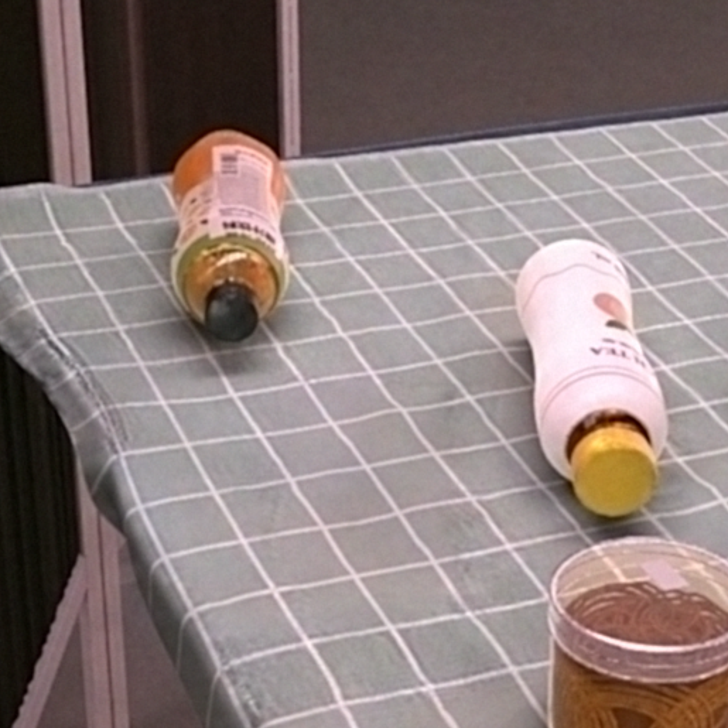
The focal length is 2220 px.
> Which is the closer of the two, pixel (380, 663) or the white drink bottle at (580, 320)? Answer in a sentence.
From the camera's viewpoint, the closer of pixel (380, 663) and the white drink bottle at (580, 320) is pixel (380, 663).
> i need the depth for the orange drink bottle at (226, 168)
Answer in a sentence.
The image puts the orange drink bottle at (226, 168) at a depth of 131.6 cm.
> Depth estimate for pixel (250, 725), please. Tell me briefly.
Pixel (250, 725) appears at a camera distance of 94.4 cm.
